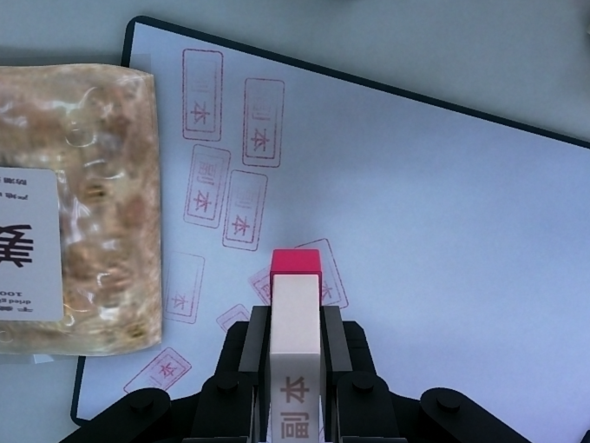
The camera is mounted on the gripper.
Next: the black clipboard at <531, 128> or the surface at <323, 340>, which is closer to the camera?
The surface at <323, 340>.
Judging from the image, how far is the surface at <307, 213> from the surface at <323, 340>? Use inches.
Around 3.6 inches.
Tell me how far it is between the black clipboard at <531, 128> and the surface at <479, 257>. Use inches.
Around 2.5 inches.
